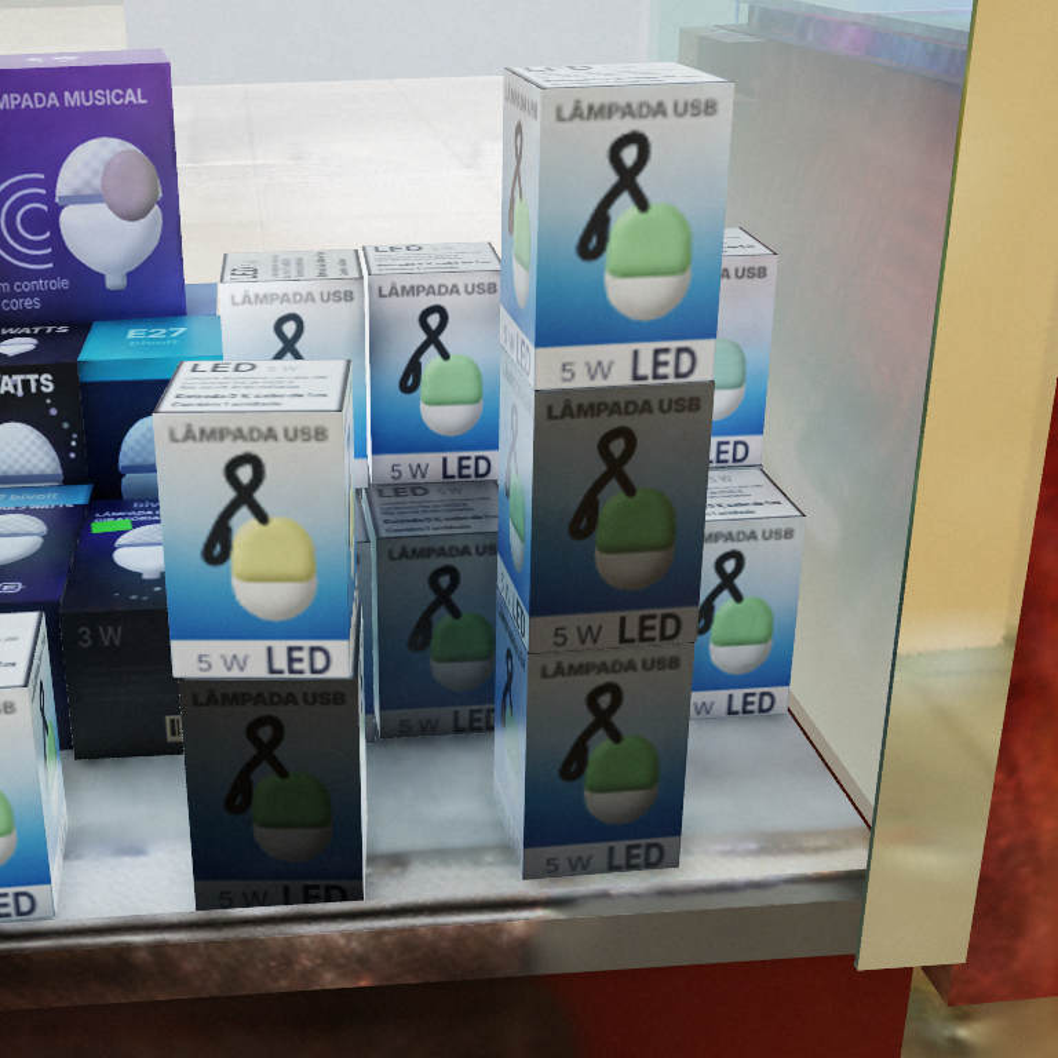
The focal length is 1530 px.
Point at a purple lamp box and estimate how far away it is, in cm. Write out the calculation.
Location: (106, 161)
Endpoints: (54, 52), (72, 323)
Size in the image = √((72 - 54)² + (323 - 52)²) = 272 px
True size ≈ 13.6 cm
Depth = focal length · true size / size in the image = 1530 · 13.6 / 272 = 76.5 cm
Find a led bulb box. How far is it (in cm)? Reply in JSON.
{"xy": [561, 802], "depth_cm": 55.3}
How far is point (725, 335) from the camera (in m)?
0.667
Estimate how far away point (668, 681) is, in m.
0.538
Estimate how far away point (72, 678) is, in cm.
63.5
